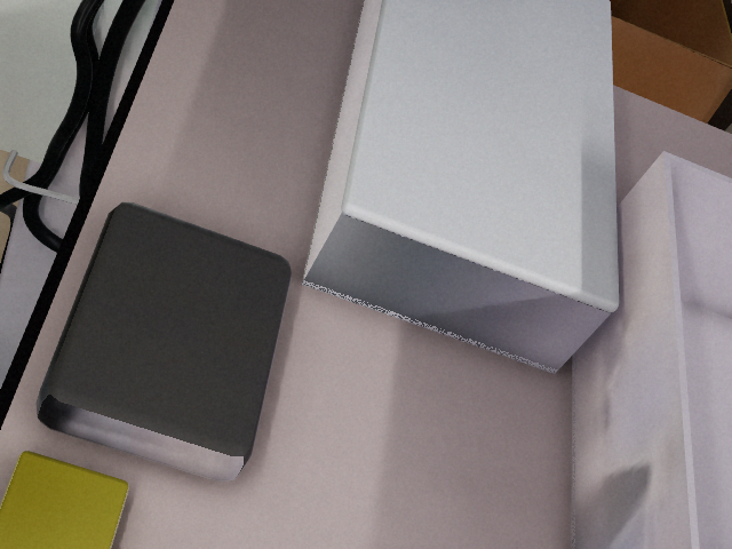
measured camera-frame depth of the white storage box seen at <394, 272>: 43.1 cm
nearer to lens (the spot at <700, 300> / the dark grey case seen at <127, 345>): The dark grey case seen at <127, 345>
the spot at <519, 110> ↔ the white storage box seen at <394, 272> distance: 9.8 cm
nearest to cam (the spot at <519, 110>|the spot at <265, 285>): The spot at <265, 285>
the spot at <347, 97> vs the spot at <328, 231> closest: The spot at <328, 231>
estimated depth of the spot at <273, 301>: 40.5 cm
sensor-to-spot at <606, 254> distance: 44.3 cm
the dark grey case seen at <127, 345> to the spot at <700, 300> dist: 27.0 cm
